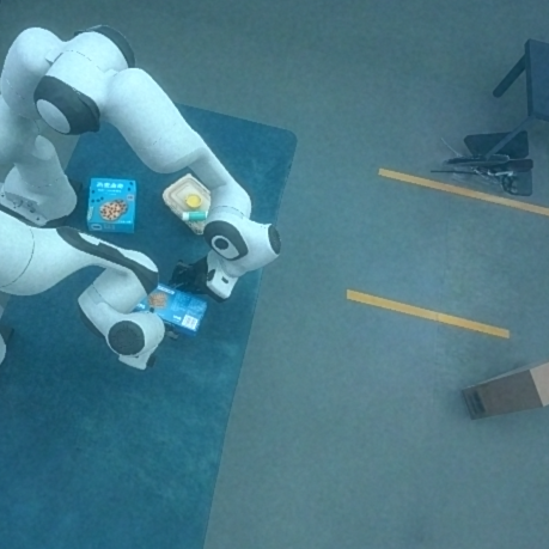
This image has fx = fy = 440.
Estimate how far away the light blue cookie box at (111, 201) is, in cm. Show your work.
Physical span ≈ 16.4 cm
Edge pixels: (110, 231), (113, 179)
Apparent span = sqrt((113 - 110)^2 + (231 - 179)^2) = 52 px
Distance from the camera = focal length * physical span / apparent span = 440 * 16.4 / 52 = 138.8 cm
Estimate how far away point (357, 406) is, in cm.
201.3
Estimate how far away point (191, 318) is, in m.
1.172
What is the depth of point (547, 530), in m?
1.924
